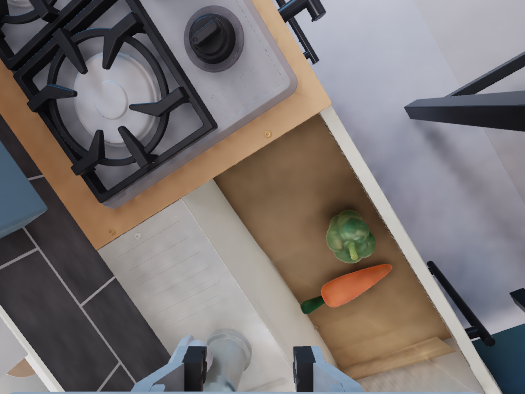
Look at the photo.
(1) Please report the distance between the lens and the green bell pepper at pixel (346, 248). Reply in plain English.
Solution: I'd estimate 31.0cm.
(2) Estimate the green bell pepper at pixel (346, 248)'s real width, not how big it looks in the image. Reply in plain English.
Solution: Somewhere near 4.6cm.
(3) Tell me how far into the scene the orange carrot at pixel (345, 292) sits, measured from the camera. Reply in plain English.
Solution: 34.7cm.
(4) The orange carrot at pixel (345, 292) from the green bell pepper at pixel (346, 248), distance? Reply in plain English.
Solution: They're about 7.2cm apart.
